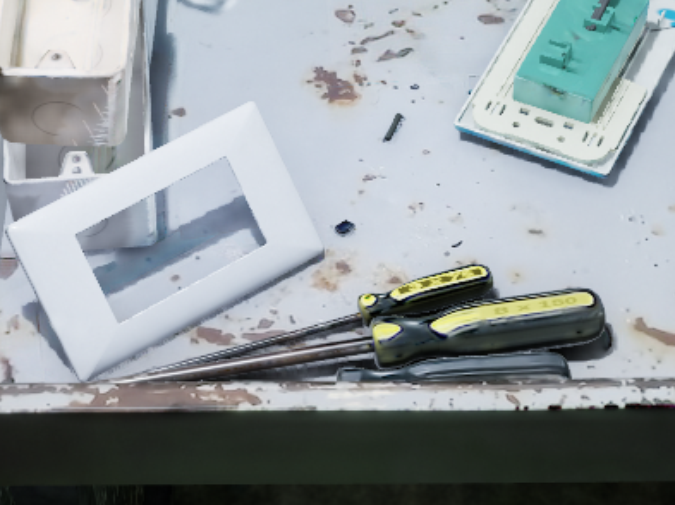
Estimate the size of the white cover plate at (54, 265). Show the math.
Real span ≈ 11.9 cm
Edge pixels: (41, 306), (291, 177)
Apparent span = √((291 − 41)² + (306 − 177)²) = 281 px
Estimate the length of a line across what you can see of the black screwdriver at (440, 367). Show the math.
Real span ≈ 8.7 cm
Edge pixels: (338, 370), (568, 365)
Apparent span = √((568 − 338)² + (370 − 365)²) = 230 px
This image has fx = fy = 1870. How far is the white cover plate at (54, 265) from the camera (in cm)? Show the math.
Depth = focal length × real span / apparent span = 1870 × 11.9 / 281 = 79.2 cm
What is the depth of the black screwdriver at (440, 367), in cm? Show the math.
Depth = focal length × real span / apparent span = 1870 × 8.7 / 230 = 70.7 cm
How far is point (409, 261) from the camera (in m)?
0.780
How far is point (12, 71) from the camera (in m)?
0.741
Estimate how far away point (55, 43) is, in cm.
80.9
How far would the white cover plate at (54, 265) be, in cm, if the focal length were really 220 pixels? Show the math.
Depth = focal length × real span / apparent span = 220 × 11.9 / 281 = 9.3 cm
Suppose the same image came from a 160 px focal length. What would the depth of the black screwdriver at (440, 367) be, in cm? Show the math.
Depth = focal length × real span / apparent span = 160 × 8.7 / 230 = 6.1 cm
